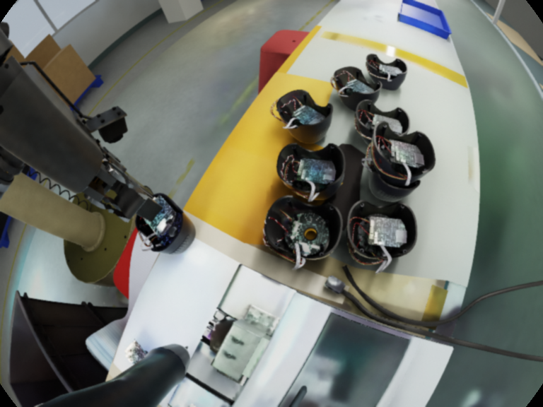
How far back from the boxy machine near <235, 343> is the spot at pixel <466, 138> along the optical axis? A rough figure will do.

16 centimetres

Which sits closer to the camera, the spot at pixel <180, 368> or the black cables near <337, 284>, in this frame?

the spot at pixel <180, 368>

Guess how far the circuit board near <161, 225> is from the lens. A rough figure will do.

24 centimetres

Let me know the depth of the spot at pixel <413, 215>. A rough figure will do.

23 centimetres

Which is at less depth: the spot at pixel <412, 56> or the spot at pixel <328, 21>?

the spot at pixel <412, 56>

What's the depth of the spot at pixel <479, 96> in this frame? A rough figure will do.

37 centimetres

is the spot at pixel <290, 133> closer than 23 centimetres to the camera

no

